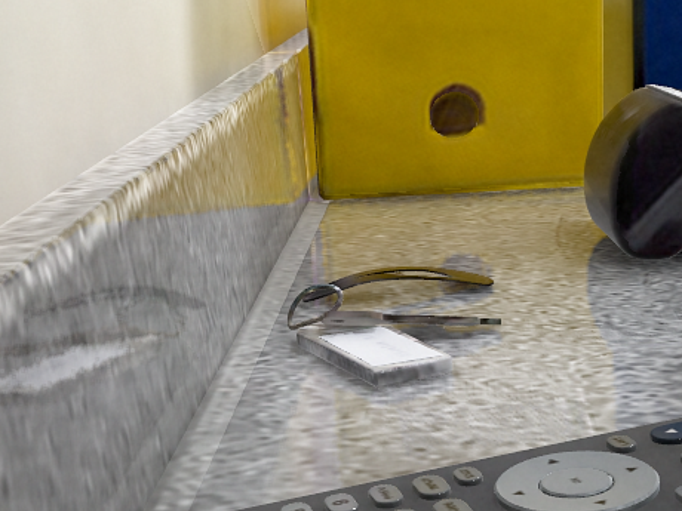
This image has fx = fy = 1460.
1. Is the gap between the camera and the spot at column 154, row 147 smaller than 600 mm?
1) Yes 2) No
1
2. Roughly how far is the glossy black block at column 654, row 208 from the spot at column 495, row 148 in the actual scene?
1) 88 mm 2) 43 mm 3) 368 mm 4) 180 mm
4
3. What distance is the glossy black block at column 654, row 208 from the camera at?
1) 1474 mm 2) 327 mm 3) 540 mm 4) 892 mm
3
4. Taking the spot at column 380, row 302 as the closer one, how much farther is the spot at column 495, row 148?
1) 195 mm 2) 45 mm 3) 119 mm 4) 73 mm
1
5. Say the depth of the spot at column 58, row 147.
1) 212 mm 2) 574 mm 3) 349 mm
3
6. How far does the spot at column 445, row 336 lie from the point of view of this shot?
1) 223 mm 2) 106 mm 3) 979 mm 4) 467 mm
4
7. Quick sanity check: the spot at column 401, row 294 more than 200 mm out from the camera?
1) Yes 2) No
1
